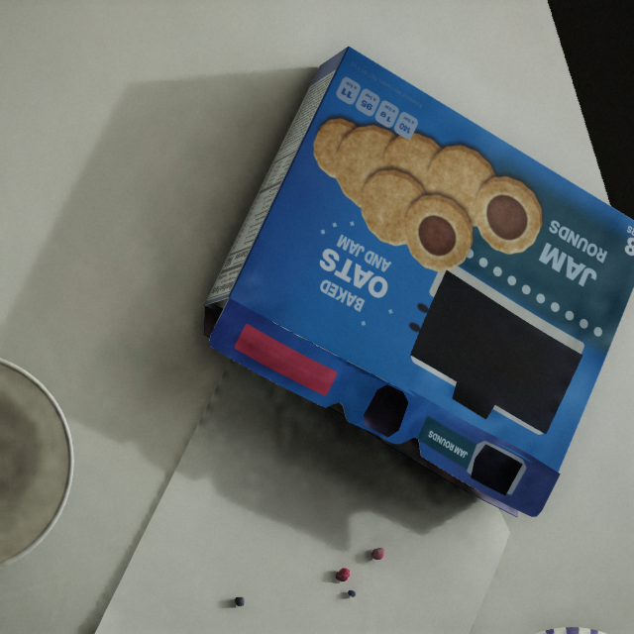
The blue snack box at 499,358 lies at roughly 30.3 inches from the camera.
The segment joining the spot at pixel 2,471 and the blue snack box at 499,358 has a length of 10.0 inches.
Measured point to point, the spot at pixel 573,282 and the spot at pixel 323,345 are 5.7 inches apart.
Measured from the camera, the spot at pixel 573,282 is 31.2 inches away.
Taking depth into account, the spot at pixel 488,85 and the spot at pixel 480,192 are 3.3 inches apart.
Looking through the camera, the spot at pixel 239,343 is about 28.6 inches away.
